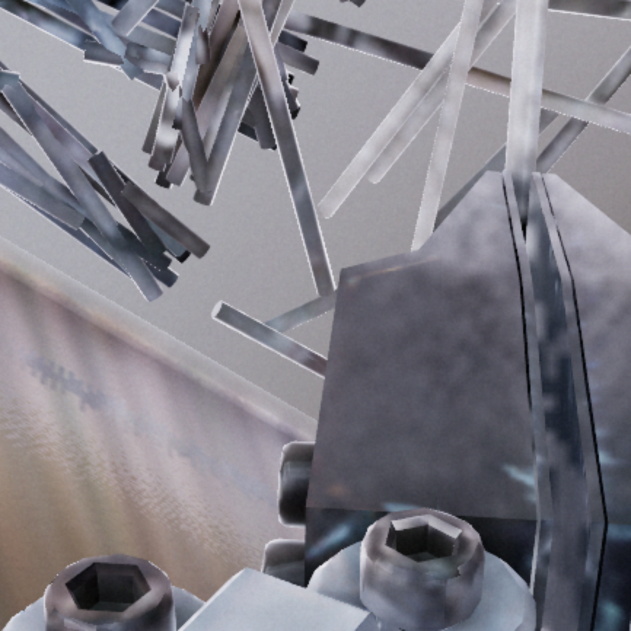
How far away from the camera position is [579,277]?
0.097 m

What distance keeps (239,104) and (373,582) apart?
16.4cm

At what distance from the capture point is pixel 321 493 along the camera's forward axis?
0.247 feet

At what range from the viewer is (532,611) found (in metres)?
0.066

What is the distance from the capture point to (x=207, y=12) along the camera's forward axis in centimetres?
21.8

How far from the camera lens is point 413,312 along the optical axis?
9.2 centimetres

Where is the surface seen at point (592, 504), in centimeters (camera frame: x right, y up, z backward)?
(1.3, -0.9, -7.5)

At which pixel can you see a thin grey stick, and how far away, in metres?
(529, 114), 0.127 metres

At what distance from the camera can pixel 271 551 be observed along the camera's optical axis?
84mm

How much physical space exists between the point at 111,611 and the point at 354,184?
17.2cm

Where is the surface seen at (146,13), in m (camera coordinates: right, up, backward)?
(-0.023, 0.042, -0.218)

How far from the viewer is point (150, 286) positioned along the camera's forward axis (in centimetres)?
23.4

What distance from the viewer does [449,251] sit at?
0.102m
